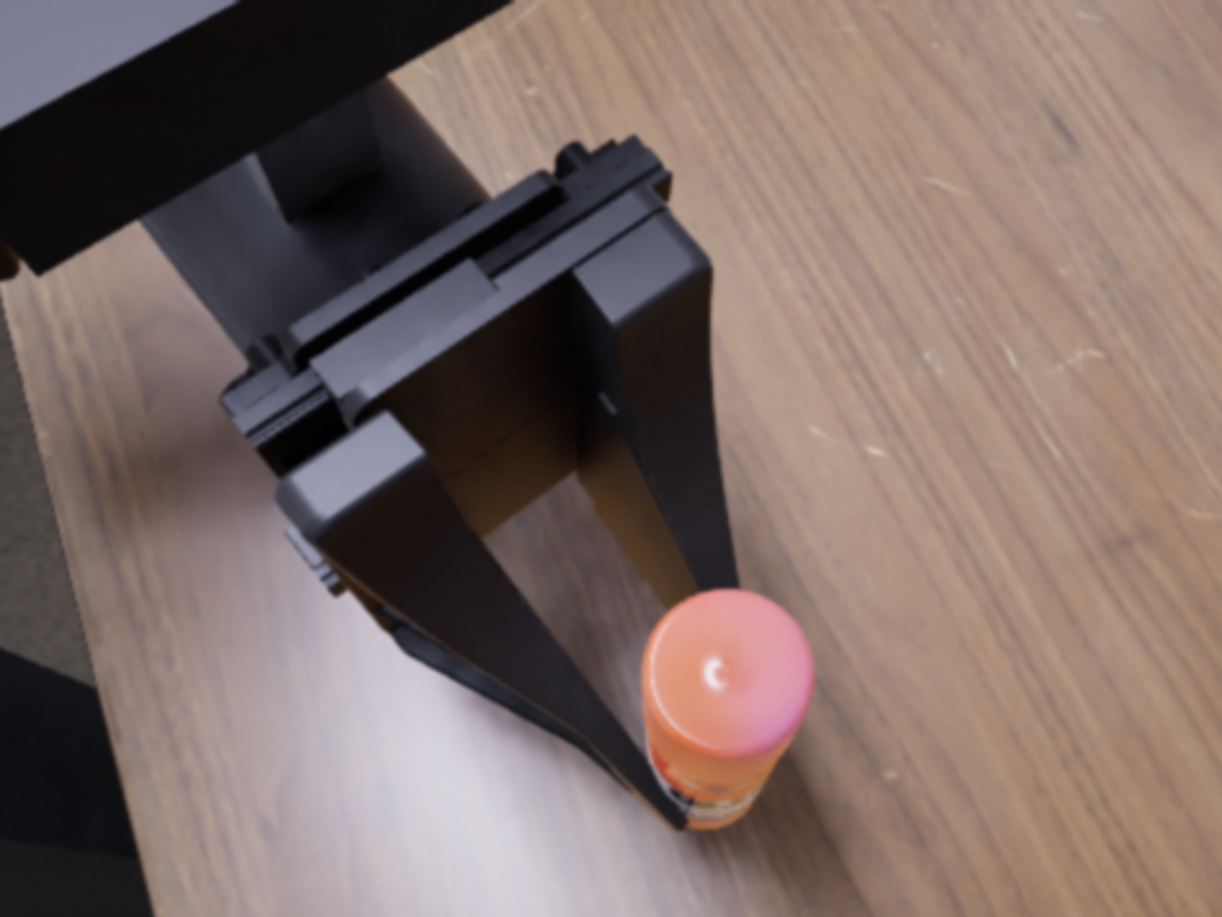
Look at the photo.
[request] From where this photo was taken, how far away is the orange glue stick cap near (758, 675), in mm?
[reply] 180
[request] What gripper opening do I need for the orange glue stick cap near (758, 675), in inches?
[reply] 1.0
